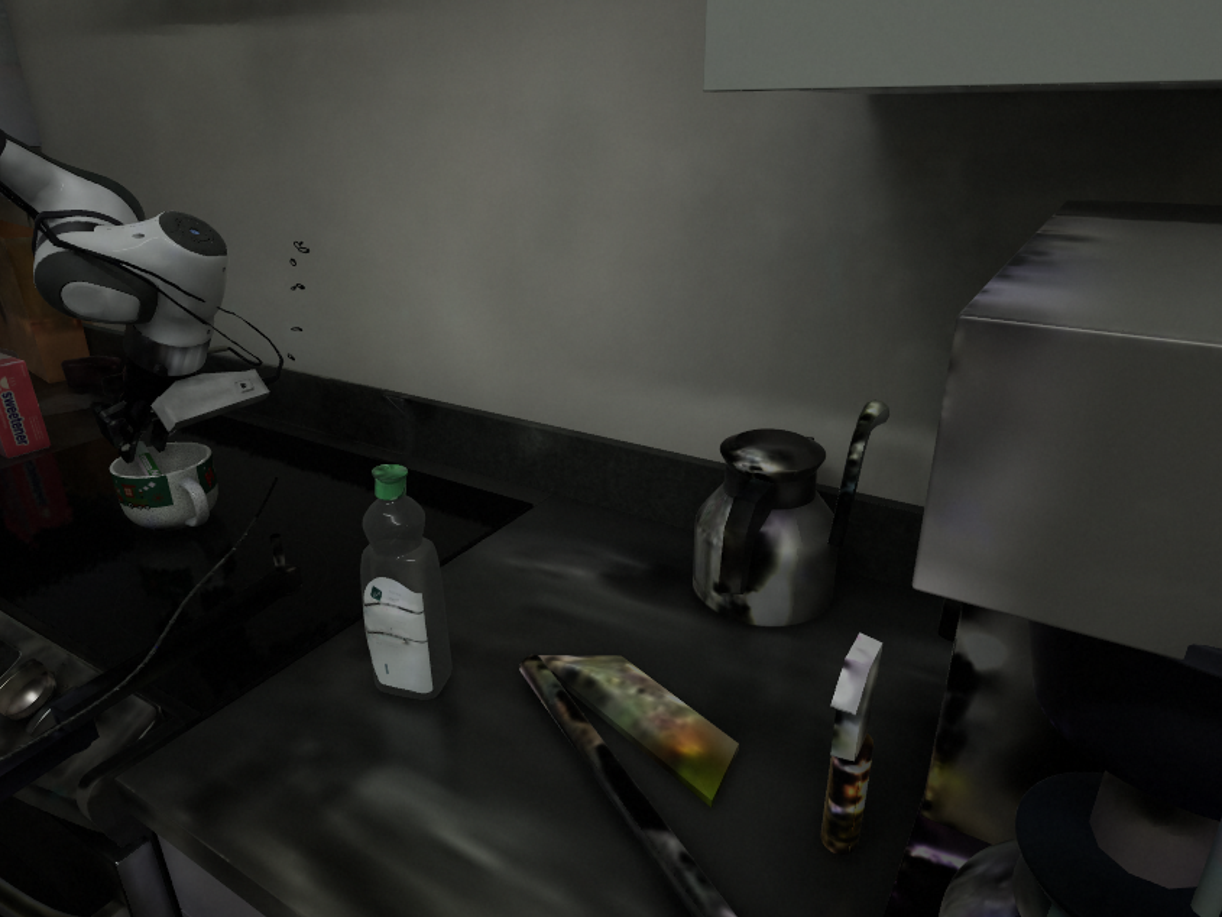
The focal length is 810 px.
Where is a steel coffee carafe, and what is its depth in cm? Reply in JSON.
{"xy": [770, 469], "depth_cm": 83.1}
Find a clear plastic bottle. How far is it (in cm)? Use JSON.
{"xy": [418, 648], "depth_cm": 74.7}
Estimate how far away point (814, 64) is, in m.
0.47
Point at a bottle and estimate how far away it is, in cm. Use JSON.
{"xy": [856, 762], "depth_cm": 57.0}
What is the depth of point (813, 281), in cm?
90.2
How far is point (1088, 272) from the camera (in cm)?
32.3
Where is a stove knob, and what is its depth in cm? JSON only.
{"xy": [18, 683], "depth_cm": 78.0}
